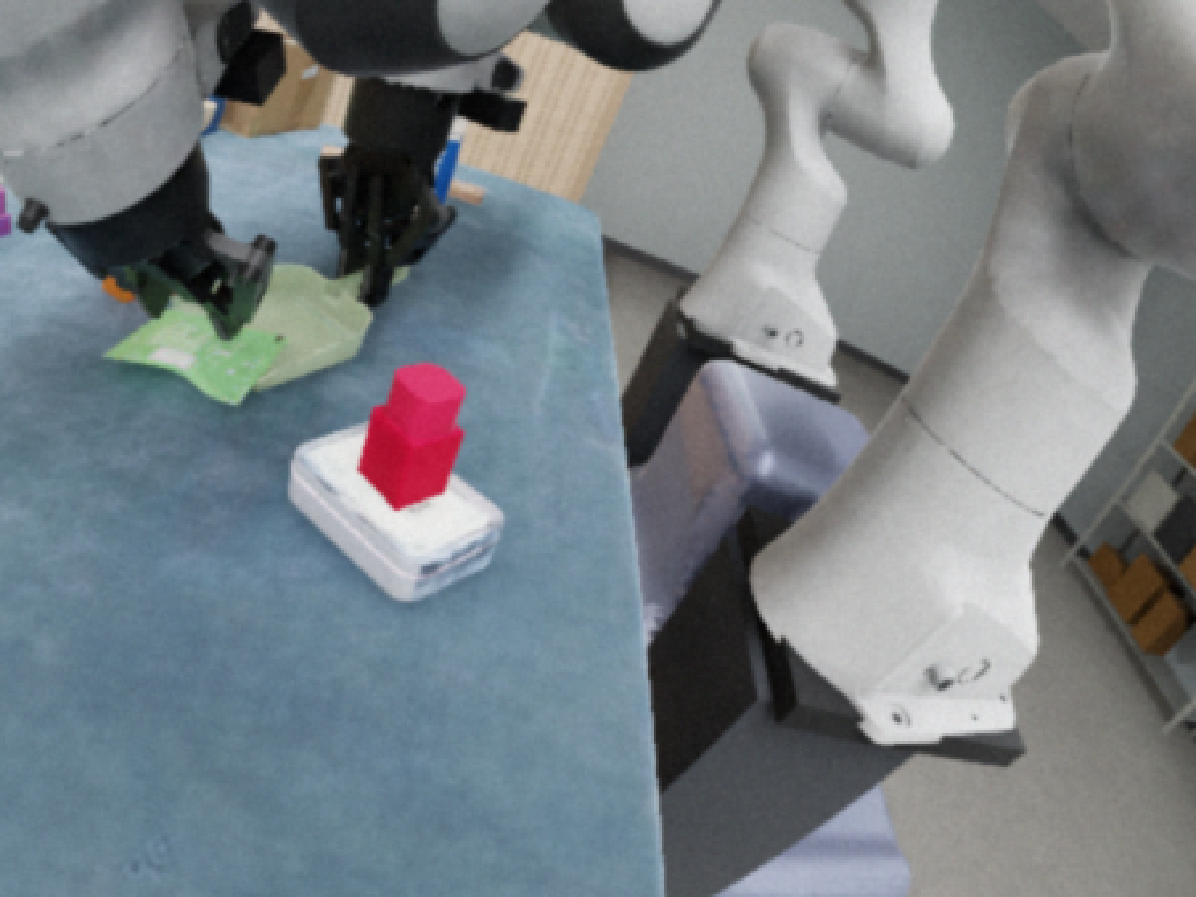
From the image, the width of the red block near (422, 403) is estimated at 4.2 cm.
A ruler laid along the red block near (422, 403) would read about 6.6 cm.
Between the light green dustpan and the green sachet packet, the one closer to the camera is the green sachet packet.
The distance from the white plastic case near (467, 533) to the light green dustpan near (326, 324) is 24.8 cm.
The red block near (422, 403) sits 26.9 cm from the camera.
